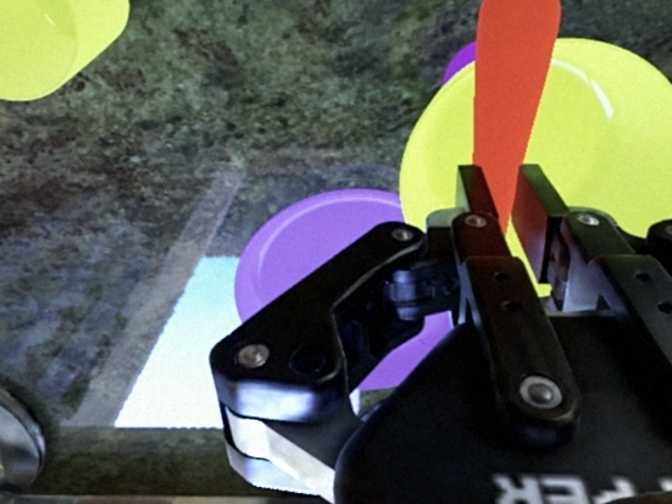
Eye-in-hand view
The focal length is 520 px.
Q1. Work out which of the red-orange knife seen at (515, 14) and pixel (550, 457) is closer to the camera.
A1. It looks like pixel (550, 457) is nearer.

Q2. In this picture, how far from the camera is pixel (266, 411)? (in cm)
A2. Around 8.8 cm.

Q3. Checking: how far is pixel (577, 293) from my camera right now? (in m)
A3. Estimated at 0.113 m.

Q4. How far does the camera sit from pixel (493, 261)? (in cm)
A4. 10.1 cm.

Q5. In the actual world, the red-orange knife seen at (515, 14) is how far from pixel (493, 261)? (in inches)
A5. That's roughly 3.0 in.

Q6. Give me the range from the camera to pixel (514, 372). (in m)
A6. Its depth is about 0.076 m.

